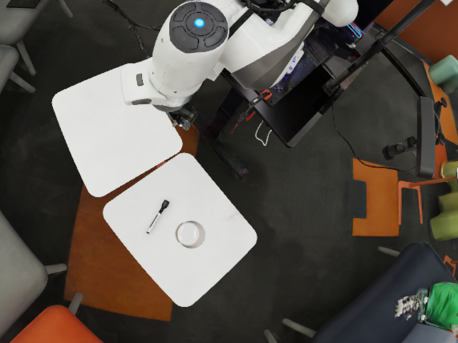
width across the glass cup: 3.5 inches
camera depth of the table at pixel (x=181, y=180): 32.5 inches
